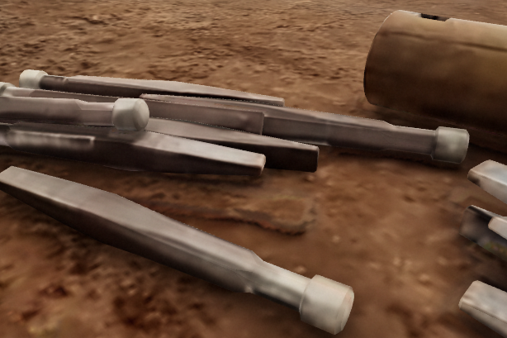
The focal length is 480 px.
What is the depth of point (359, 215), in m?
0.241
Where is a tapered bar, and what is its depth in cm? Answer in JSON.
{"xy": [43, 194], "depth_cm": 24.5}
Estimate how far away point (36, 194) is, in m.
0.247
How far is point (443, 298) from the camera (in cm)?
19.5
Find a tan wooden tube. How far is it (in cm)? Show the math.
Location: (460, 73)
Edge pixels: (443, 122), (458, 19)
Size in the image = sqrt((458 - 443)**2 + (122 - 19)**2) = 104 px
Actual size ~ 6.1 cm
Depth = focal length * actual size / size in the image = 480 * 6.1 / 104 = 28.2 cm
